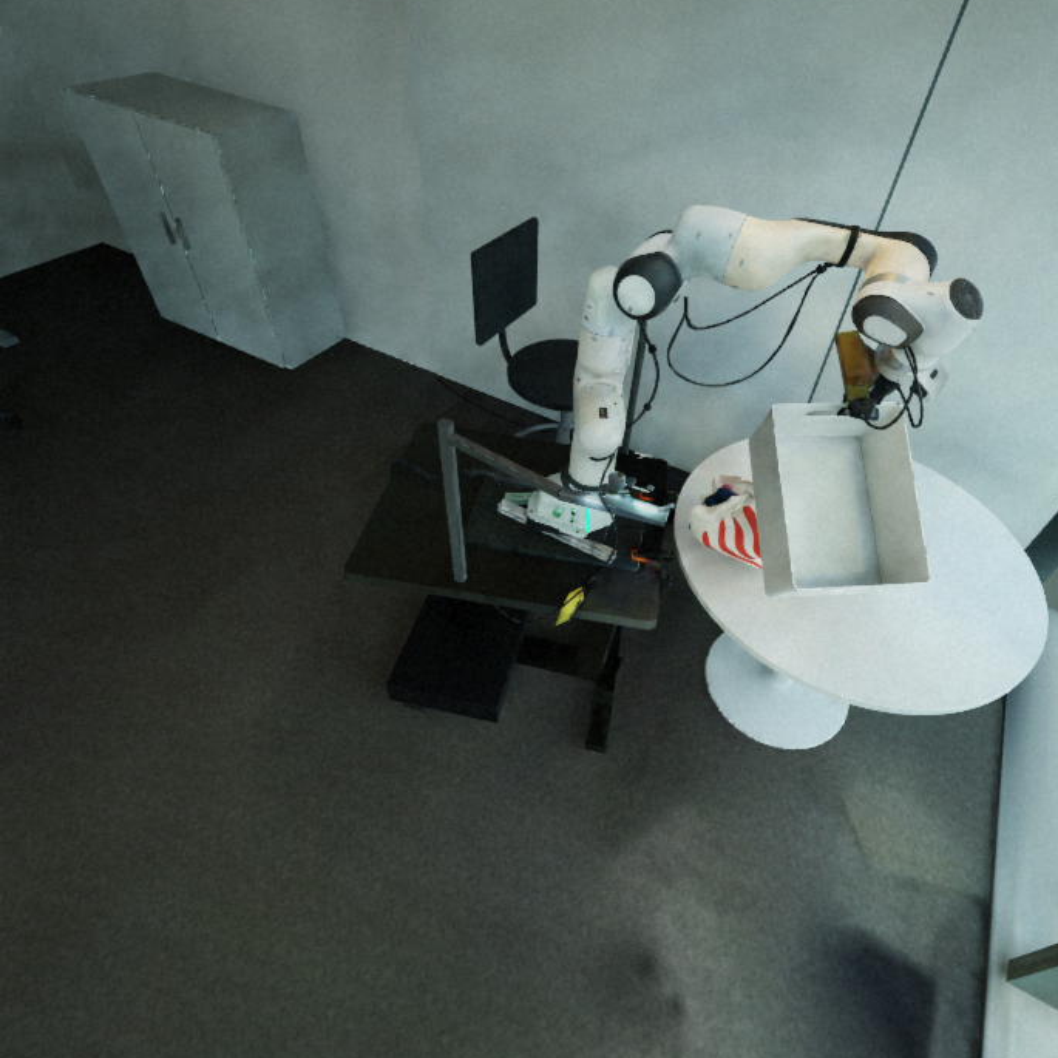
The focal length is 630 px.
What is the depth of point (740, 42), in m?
1.908
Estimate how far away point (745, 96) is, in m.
1.989
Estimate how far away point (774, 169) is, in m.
2.078
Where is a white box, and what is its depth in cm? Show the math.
Location: (816, 470)
Opposite edges: (827, 403), (848, 594)
Apparent size = √((848 − 827)² + (594 − 403)²) = 192 px
Real size ≈ 38.6 cm
Depth = focal length × real size / apparent size = 630 × 38.6 / 192 = 126.7 cm
